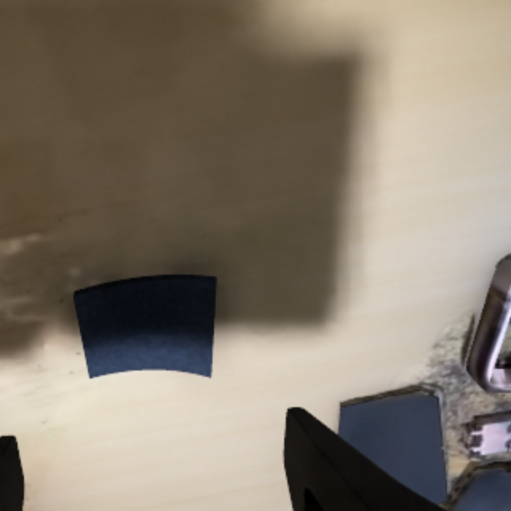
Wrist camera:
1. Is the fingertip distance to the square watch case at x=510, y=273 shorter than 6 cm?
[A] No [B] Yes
A
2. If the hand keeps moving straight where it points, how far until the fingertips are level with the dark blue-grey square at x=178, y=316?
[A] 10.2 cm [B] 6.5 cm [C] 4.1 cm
C
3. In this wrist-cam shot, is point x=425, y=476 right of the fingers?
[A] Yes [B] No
A
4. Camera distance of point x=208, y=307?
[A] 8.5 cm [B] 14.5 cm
B
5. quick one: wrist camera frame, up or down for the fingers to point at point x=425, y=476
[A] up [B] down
B
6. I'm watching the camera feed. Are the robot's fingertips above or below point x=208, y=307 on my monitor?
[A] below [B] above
A
